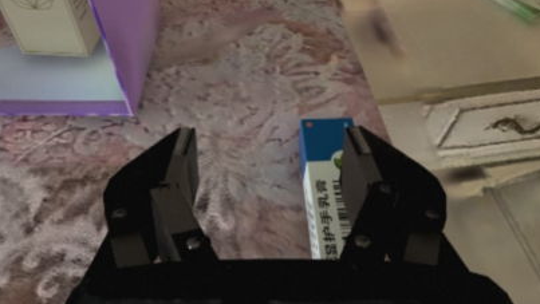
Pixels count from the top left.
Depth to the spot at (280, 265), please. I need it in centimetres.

8.5

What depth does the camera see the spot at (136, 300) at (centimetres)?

7.7

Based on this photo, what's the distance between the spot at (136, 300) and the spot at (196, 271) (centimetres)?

1.2

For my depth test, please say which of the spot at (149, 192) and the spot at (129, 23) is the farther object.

spot at (129, 23)

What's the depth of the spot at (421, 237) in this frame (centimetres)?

11.8

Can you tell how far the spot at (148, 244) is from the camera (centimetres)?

13.7

